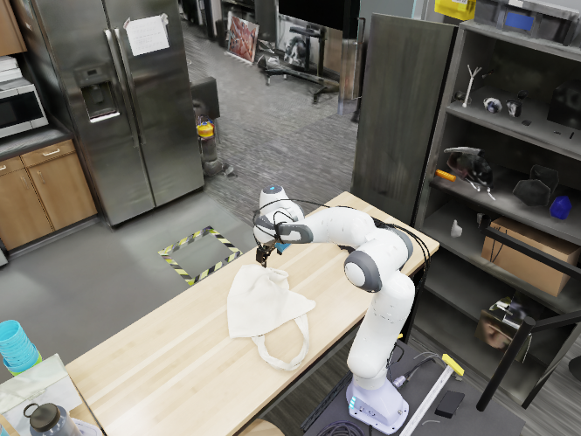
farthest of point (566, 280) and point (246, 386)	point (566, 280)
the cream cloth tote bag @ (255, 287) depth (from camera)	1.7 m
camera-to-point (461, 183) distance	2.3 m
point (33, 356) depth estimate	1.3 m
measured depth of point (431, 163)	2.2 m
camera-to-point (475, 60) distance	2.1 m
